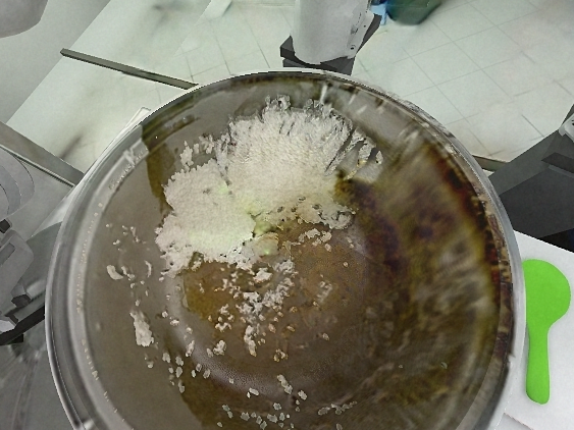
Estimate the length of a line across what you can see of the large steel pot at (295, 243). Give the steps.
True size ≈ 45.8 cm
Edges: (44, 310), (525, 310)
Apparent size = 525 - 44 = 481 px
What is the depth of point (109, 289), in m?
0.318
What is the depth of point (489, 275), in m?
0.205
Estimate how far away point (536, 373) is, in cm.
32.2
